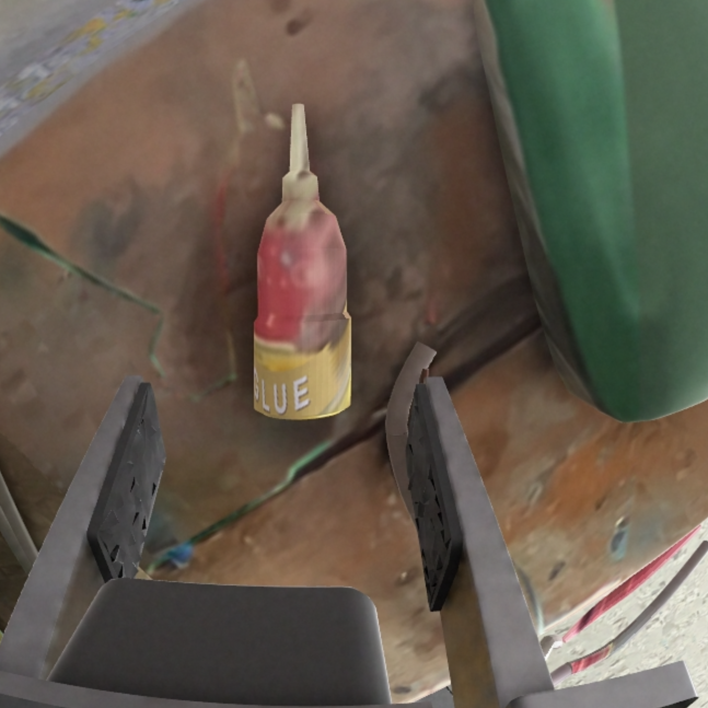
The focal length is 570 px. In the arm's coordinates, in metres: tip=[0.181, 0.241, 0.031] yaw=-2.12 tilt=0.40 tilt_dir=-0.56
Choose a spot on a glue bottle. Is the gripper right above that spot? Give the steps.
Glue bottle: at (305, 252)
Going straight down, the gripper lands at: (289, 371)
Gap right in the picture ≈ 0.005 m
Gap up in the picture ≈ 0.037 m
Picture right, in the arm's axes = (cos(yaw), sin(yaw)) = (cos(-2.12), sin(-2.12)) = (-0.522, -0.853)
Picture up, in the arm's axes = (-sin(yaw), cos(yaw)) = (0.853, -0.522)
Move = gap right × picture right + gap up × picture up = 0.005 × (-0.522, -0.853) + 0.037 × (0.853, -0.522) = (0.029, -0.024) m
Goal = tip + move = (0.181, 0.241) + (0.029, -0.024) = (0.210, 0.217) m
Length of the move = √(0.029² + (-0.024)²) = 0.038 m
Lined up (within 0.02 m)? 0.038 ≥ 0.02, so no
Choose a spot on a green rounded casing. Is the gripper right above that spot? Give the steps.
Green rounded casing: at (592, 11)
Going straight down, the gripper lands at: (289, 371)
Gap right in the picture ≈ 0.096 m
Gap up in the picture ≈ 0.119 m
Picture right, in the arm's axes = (cos(yaw), sin(yaw)) = (cos(-2.12), sin(-2.12)) = (-0.522, -0.853)
Picture up, in the arm's axes = (-sin(yaw), cos(yaw)) = (0.853, -0.522)
Move = gap right × picture right + gap up × picture up = 0.096 × (-0.522, -0.853) + 0.119 × (0.853, -0.522) = (0.051, -0.144) m
Goal = tip + move = (0.181, 0.241) + (0.051, -0.144) = (0.232, 0.097) m
Length of the move = √(0.051² + (-0.144)²) = 0.153 m
Lined up (within 0.02 m)? 0.153 ≥ 0.02, so no
